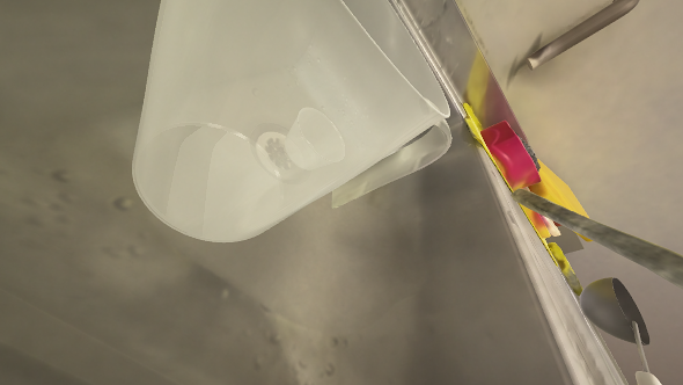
(1) What's the distance to the yellow cleaning cloth at (476, 135) from the camera position? Answer in millimetres. Tell me briefly.
Solution: Looks like 290mm.
(2) If I'm looking through this camera, how far away is the grey utensil at (610, 312)? Answer in millimetres. Tell me briefly.
Solution: Roughly 286mm from the viewpoint.
(3) dist the metal potato ricer at (678, 267) to the yellow cleaning cloth at (476, 135)? Answer in millimetres. Tell me briefly.
Solution: Around 202mm.
(4) In terms of distance from the camera, by what margin does the surface at (388, 303) exceed the translucent plastic jug at (264, 62)? Answer in millimetres. Tell me briefly.
Solution: 121mm.
(5) What depth does the camera see the metal potato ricer at (678, 267) at? Answer in millimetres. Tell me briefly.
Solution: That's 134mm.
(6) Compute the depth of the surface at (283, 237) in camera coordinates. Answer in millimetres. Tell me briefly.
Solution: Its depth is about 204mm.
(7) What's farther from the viewpoint: the surface at (541, 73) or the surface at (421, 230)? Tell me briefly.
Solution: The farther one is the surface at (541, 73).
(8) In this image, which is closer: the surface at (202, 273) or the surface at (88, 292)? Tell me briefly.
Solution: That would be the surface at (88, 292).
